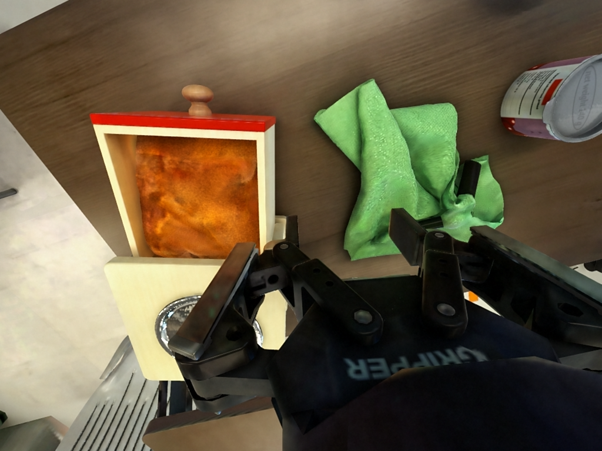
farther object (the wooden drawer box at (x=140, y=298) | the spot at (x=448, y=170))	spot at (x=448, y=170)
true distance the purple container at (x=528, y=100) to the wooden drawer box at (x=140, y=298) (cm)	38.3
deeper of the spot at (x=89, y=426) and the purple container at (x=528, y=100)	spot at (x=89, y=426)
